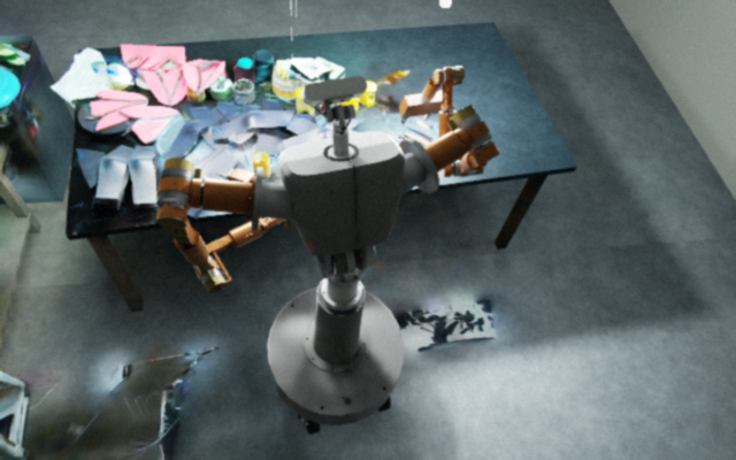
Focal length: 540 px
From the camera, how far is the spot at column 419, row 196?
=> Around 3.04 m.
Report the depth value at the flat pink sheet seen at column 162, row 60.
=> Around 2.37 m.
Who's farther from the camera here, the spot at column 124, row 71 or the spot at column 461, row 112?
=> The spot at column 124, row 71.
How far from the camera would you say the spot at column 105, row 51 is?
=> Around 2.39 m.
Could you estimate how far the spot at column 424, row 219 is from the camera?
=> Around 2.96 m.
